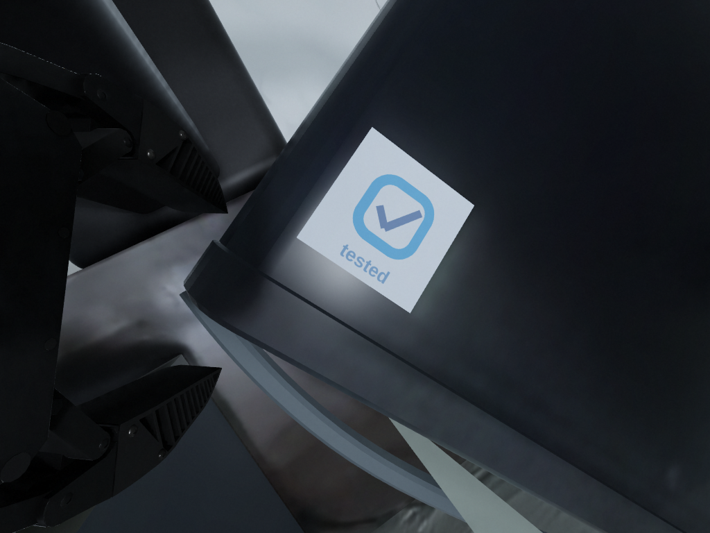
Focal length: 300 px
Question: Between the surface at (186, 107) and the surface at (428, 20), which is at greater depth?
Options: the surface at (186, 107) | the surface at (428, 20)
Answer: the surface at (186, 107)

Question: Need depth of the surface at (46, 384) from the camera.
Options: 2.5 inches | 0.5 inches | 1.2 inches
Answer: 2.5 inches

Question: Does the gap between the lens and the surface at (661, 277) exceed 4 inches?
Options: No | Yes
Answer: Yes

